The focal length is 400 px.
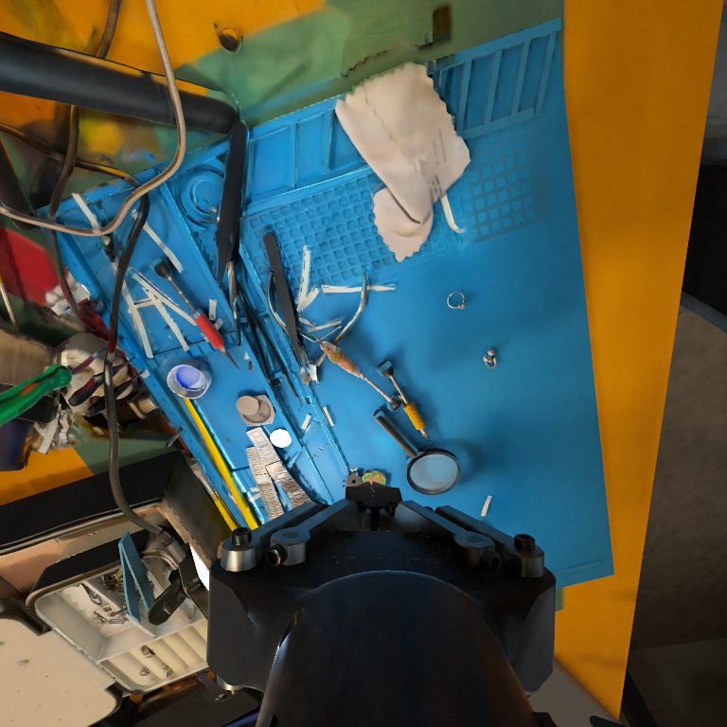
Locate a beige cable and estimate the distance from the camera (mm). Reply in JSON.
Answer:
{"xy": [173, 86], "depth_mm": 218}

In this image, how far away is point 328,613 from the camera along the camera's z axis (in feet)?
0.240

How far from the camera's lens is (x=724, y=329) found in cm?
46.1

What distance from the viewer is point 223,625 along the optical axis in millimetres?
99

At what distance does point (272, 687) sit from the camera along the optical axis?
0.220 ft

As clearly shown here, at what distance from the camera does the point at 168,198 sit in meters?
0.267

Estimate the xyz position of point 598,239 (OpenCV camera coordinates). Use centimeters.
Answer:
(17.3, -9.1, 29.3)

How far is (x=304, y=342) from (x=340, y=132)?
150 mm

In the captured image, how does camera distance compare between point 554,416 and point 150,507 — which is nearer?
point 150,507

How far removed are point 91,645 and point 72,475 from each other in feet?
0.475

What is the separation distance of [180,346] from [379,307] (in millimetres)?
162

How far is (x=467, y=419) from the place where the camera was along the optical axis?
0.358m

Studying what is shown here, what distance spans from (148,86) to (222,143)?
47mm

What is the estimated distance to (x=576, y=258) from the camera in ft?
0.976

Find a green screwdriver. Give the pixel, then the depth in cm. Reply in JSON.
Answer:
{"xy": [12, 403], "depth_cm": 20.1}

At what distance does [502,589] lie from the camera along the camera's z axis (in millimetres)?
100

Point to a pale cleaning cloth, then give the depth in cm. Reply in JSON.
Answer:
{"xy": [404, 150], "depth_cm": 25.3}

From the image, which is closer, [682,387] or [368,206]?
[368,206]

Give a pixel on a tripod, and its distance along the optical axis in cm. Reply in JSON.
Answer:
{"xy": [132, 94], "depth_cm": 21.2}

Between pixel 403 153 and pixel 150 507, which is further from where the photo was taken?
pixel 150 507

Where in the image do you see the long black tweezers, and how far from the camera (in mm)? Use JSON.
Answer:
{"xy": [249, 316], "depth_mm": 299}

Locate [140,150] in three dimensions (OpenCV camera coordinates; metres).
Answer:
(-0.147, -0.140, 0.263)
